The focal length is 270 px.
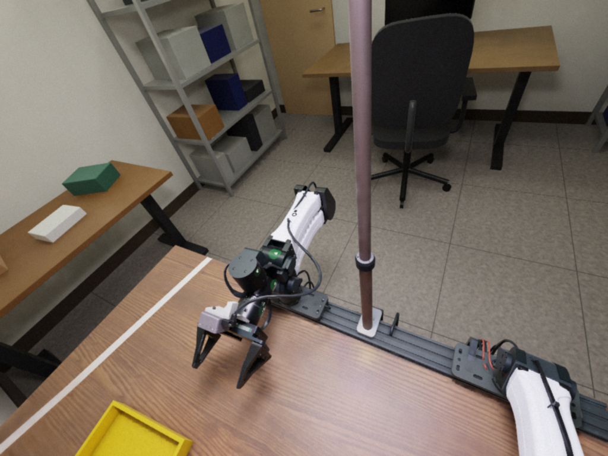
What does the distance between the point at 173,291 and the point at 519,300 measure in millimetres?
1604

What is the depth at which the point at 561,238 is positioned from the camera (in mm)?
1558

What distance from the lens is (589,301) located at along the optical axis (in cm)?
130.6

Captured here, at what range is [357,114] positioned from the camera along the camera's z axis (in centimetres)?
28.5

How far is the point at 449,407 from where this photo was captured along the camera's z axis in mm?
543

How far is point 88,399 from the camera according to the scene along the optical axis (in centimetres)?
68.8

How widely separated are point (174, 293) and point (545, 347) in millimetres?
1576

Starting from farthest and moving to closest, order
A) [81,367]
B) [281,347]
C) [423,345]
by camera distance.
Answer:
[81,367] → [281,347] → [423,345]

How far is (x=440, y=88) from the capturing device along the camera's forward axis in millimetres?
1375

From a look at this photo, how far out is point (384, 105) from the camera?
5.015ft

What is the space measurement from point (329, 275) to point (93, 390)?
121.3cm

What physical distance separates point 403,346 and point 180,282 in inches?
27.63

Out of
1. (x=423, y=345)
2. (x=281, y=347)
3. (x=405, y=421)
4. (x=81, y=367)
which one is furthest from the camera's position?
(x=81, y=367)

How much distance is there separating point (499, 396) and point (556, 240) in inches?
59.28

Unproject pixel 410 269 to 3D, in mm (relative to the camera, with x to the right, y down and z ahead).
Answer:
(634, 246, 1603)

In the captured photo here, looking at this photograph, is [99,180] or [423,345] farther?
[99,180]

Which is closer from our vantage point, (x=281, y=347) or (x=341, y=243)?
(x=281, y=347)

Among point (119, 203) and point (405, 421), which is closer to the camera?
point (405, 421)

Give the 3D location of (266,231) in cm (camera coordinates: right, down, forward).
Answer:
(-28.6, 2.9, 204.6)

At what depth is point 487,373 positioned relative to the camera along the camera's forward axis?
53.2 cm

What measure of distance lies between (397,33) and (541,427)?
4.766 feet

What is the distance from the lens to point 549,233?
1596 mm

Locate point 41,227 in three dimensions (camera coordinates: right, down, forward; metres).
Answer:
(-1.263, -0.004, 1.298)
